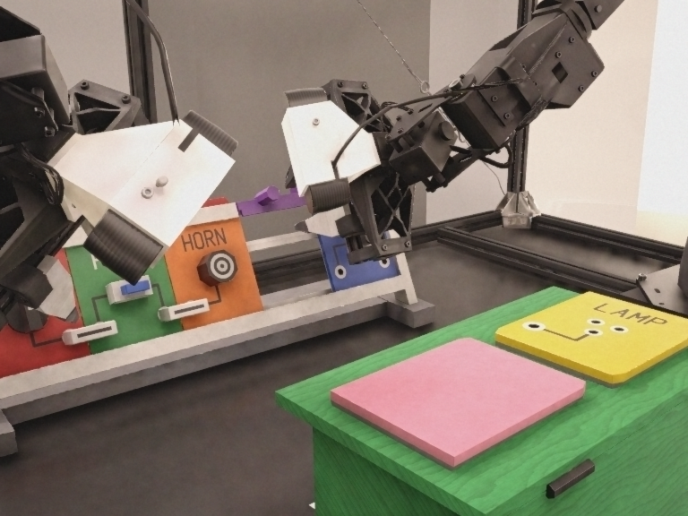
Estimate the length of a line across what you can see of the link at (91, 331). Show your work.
Actual size ≈ 4.1 cm
Endpoints: (63, 339), (116, 326)
Size in pixels = √((116 - 63)² + (339 - 326)²) = 55 px
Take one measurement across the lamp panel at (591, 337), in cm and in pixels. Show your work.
Actual size ≈ 8.3 cm
Endpoints: (523, 318), (668, 359)
Size in pixels = √((668 - 523)² + (359 - 318)²) = 151 px
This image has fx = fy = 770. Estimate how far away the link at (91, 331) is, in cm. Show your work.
Distance = focal length · actual size / size in pixels = 770 · 4.1 / 55 = 57.4 cm
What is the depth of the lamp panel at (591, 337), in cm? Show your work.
Distance = focal length · actual size / size in pixels = 770 · 8.3 / 151 = 42.3 cm
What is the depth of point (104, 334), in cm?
60.4
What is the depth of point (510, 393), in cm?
36.8
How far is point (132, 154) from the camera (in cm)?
34.5
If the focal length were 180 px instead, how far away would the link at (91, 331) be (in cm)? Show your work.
Distance = focal length · actual size / size in pixels = 180 · 4.1 / 55 = 13.4 cm
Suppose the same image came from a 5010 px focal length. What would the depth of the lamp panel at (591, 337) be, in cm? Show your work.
Distance = focal length · actual size / size in pixels = 5010 · 8.3 / 151 = 275.4 cm
